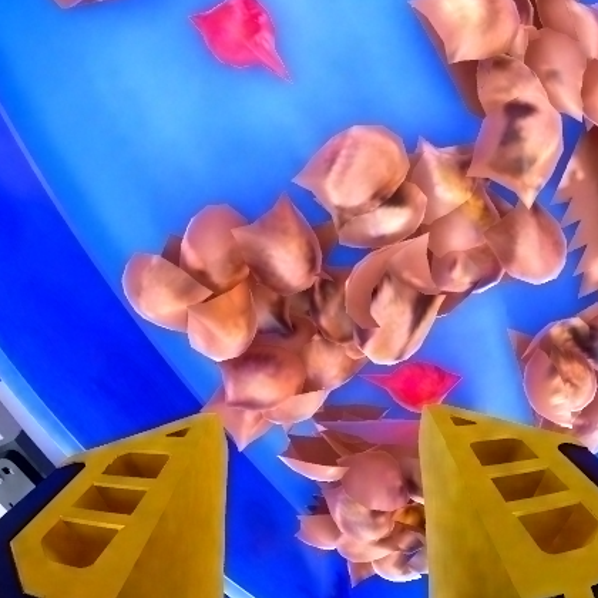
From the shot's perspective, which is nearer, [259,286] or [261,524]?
[259,286]

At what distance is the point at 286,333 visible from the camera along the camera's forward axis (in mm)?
161

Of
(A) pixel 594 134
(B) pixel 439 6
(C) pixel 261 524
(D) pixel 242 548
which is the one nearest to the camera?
(B) pixel 439 6

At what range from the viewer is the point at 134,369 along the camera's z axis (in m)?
0.174

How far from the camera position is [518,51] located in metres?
0.110

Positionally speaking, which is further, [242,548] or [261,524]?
[261,524]

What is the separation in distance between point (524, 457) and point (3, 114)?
0.226 metres

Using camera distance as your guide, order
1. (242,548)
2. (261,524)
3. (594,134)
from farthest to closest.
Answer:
(261,524), (242,548), (594,134)

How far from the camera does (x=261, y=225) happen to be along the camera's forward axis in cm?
13.7

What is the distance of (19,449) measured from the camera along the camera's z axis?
23.8 centimetres

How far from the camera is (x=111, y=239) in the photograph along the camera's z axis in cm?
17.3

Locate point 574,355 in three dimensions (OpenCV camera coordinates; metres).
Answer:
(0.113, 0.023, 0.150)

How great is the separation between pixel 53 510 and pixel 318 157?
11.2 cm

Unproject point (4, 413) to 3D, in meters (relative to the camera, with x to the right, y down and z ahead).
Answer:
(-1.061, 0.411, 1.258)

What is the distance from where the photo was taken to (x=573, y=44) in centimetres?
10.3

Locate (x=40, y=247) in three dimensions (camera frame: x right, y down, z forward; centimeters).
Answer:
(-10.5, -2.1, 15.2)

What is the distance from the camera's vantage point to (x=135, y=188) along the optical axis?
16.3cm

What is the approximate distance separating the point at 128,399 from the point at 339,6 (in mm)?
172

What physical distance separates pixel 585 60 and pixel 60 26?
20.0 centimetres

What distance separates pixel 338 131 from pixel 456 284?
0.070 metres

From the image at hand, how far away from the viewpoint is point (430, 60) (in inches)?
5.32

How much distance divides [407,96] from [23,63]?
0.164m
